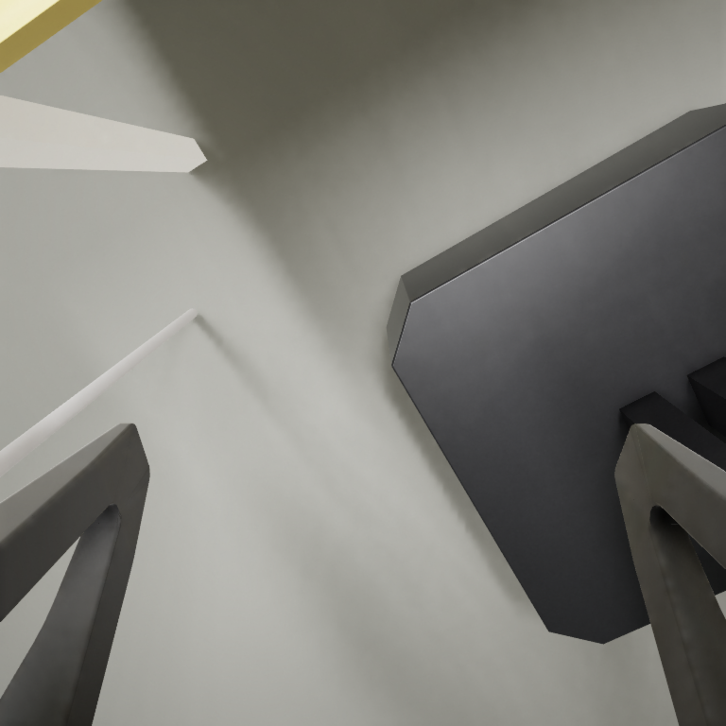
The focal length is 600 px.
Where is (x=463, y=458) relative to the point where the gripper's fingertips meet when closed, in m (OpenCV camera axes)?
(0.133, 0.112, 0.693)

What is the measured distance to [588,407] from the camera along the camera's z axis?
2.577 feet

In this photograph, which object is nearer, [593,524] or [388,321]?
[593,524]

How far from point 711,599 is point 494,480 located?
0.74 metres

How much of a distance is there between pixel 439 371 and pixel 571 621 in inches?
17.45

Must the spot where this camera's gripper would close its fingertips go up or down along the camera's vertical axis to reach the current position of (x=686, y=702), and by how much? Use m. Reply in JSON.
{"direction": "down", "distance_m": 0.037}

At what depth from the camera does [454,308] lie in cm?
74.7

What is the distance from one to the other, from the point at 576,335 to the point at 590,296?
0.168 feet

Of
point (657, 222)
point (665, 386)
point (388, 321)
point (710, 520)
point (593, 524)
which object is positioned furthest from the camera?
point (388, 321)

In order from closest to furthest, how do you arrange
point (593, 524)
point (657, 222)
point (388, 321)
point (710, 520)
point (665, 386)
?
point (710, 520) < point (657, 222) < point (665, 386) < point (593, 524) < point (388, 321)

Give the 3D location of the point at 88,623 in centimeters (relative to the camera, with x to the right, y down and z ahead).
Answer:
(-4.4, 4.2, 9.6)

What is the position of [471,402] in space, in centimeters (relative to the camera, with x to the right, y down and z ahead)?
(14.2, 5.2, 78.4)

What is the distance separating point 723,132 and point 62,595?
806 millimetres

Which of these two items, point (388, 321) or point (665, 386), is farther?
point (388, 321)

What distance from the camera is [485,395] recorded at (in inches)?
30.75

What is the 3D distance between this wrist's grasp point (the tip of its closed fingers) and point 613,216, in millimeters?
694

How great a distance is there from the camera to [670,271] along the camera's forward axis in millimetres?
732

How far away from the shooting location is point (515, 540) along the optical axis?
846 mm

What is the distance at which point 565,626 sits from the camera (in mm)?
889

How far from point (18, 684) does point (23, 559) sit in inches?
1.15

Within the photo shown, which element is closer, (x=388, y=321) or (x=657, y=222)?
(x=657, y=222)

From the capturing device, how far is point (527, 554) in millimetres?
852

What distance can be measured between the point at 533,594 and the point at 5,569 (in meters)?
0.91

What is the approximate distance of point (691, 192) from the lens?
2.310 feet

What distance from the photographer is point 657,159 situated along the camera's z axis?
0.71 metres

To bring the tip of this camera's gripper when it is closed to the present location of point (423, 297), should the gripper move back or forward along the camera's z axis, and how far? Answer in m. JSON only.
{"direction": "forward", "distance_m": 0.628}

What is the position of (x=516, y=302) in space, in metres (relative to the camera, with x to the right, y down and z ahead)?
(0.192, -0.075, 0.744)
